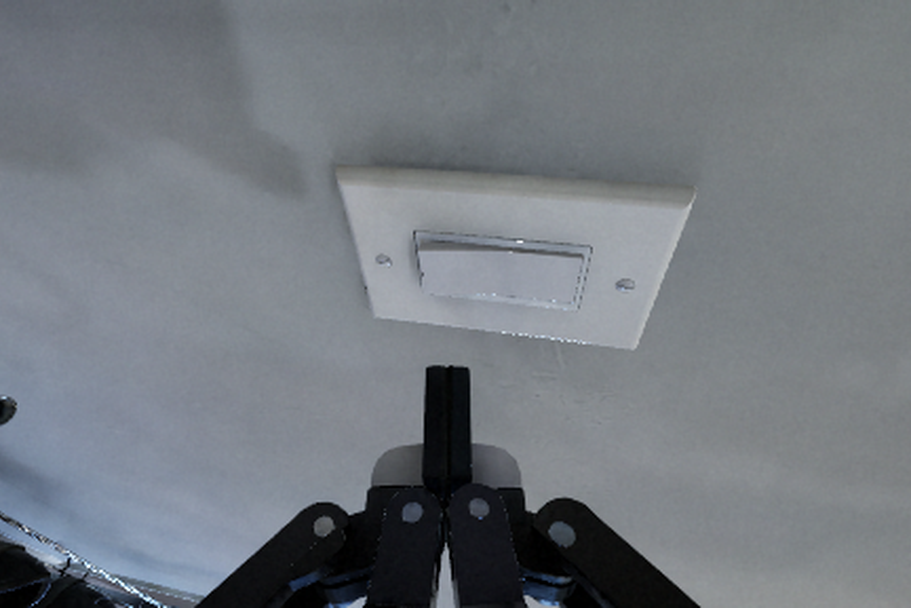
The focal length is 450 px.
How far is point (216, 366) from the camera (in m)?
0.30
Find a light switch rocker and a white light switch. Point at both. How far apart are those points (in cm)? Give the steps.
Light switch rocker: at (460, 264), depth ≈ 17.8 cm
White light switch: at (422, 210), depth ≈ 16.7 cm
Gap across the image ≈ 2.4 cm
Depth gap = 17.8 - 16.7 = 1.1 cm
Total distance = √(gap across the image² + depth gap²) = √(2.4² + 1.1²) = 2.6 cm
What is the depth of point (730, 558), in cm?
35.7
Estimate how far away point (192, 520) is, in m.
0.63
